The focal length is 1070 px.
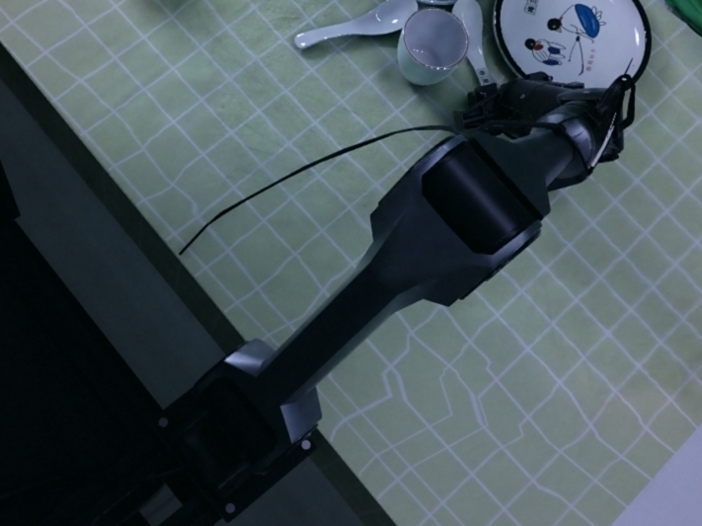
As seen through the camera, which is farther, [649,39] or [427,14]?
[649,39]

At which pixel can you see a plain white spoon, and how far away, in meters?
[392, 15], 1.186 meters

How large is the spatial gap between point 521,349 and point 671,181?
0.27 m

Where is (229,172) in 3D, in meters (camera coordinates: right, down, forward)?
(-0.127, -0.095, 1.113)

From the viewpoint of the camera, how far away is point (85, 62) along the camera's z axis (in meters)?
1.12

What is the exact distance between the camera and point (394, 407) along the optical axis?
42.50 inches

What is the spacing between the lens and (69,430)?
41.77 inches

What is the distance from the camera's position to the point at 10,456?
1045 mm

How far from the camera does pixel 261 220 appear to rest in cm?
110.5

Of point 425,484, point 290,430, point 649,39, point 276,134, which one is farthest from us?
point 649,39

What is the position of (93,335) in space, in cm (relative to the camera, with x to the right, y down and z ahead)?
(-38.1, 10.6, 159.0)

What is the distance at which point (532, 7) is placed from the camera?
122.4 cm

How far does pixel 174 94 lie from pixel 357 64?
20.4 centimetres

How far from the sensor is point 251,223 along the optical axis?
1103 millimetres

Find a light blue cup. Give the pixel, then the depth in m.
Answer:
(436,37), 1.163 m

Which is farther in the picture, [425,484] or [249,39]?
[249,39]

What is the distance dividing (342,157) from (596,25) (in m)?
0.35

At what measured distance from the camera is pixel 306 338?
0.82 metres
